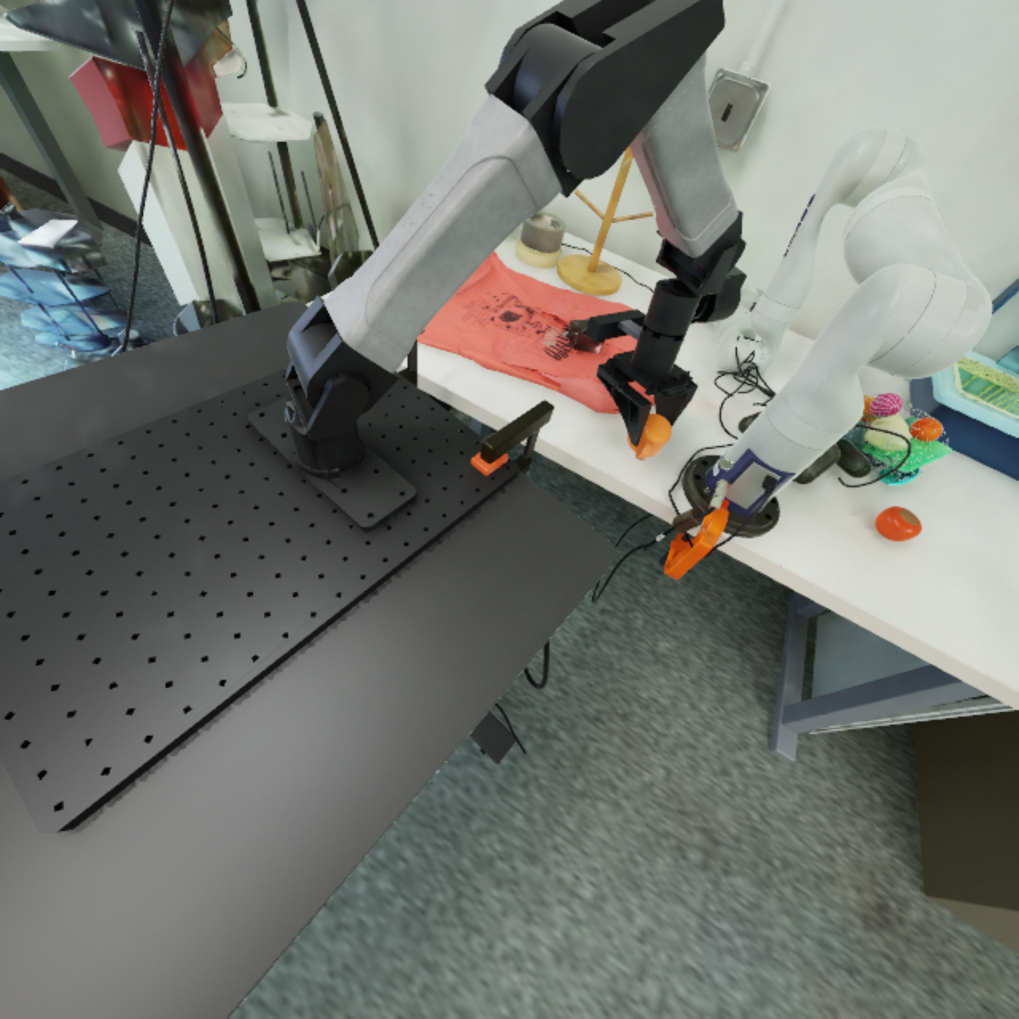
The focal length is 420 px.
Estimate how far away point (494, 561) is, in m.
0.434
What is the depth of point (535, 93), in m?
0.280
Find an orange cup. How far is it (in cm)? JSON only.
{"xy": [652, 446], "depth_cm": 61.5}
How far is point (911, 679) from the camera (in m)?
0.947
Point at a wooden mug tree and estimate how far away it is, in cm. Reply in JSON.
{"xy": [580, 277], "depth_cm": 99.4}
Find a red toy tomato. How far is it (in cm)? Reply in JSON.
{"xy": [906, 523], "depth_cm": 65.8}
